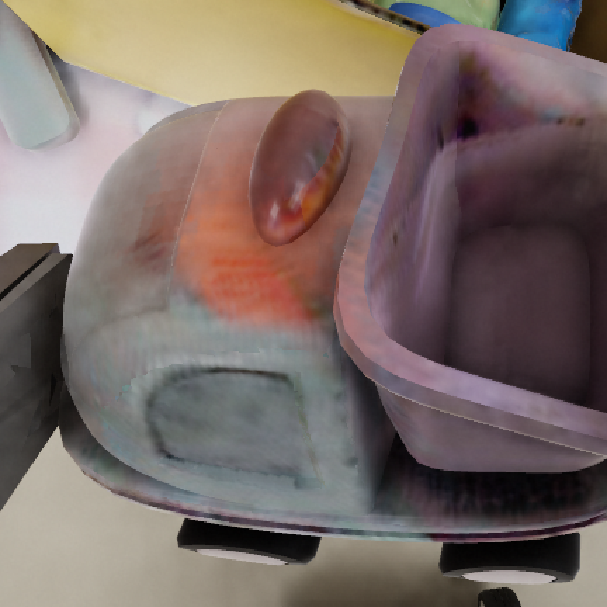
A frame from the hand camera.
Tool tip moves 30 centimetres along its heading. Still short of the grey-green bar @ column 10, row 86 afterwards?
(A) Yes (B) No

B

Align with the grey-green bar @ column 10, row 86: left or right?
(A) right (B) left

B

